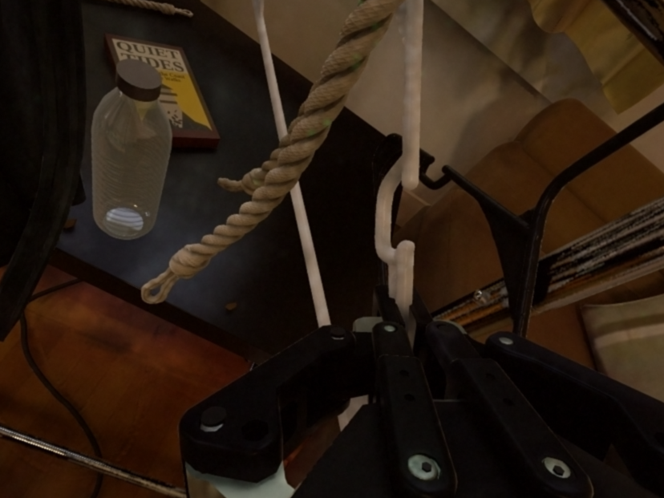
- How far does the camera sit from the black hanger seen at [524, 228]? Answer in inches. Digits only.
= 7.6
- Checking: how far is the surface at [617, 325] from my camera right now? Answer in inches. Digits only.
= 29.4
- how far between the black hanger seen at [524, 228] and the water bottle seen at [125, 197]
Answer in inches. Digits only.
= 13.0
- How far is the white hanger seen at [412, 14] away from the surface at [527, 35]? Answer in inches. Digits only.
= 38.3
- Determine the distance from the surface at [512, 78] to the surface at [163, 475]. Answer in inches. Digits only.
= 49.5
